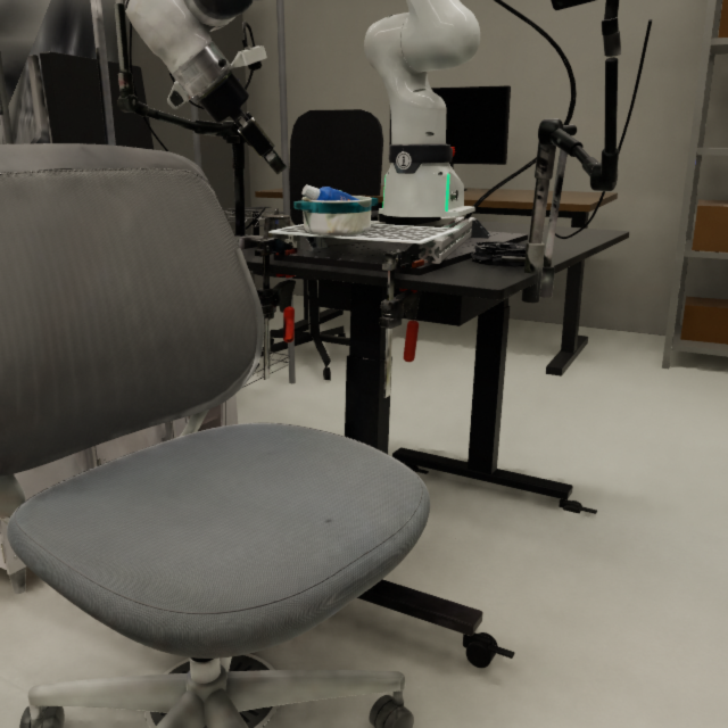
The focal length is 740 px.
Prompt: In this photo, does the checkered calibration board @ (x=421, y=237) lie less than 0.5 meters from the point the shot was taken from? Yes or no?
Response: No.

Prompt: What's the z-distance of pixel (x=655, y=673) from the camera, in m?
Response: 1.44

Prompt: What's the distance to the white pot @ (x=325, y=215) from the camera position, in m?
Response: 1.28

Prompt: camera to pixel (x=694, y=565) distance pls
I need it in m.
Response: 1.80

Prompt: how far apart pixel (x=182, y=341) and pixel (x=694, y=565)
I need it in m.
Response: 1.37

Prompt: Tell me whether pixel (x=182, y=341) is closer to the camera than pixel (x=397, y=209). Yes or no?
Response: Yes.

